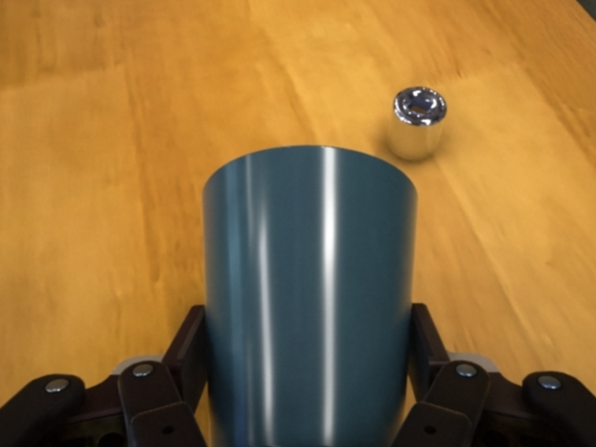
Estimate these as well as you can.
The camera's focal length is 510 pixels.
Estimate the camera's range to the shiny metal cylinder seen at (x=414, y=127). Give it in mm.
246 millimetres or so.
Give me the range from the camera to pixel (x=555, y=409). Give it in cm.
Somewhere near 10.9 centimetres.
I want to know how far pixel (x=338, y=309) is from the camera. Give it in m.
0.138 metres from the camera.
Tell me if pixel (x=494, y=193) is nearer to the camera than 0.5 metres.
Yes
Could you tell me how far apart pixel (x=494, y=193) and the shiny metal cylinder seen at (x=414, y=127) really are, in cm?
roughly 5.4 centimetres
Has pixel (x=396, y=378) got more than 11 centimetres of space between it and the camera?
Yes
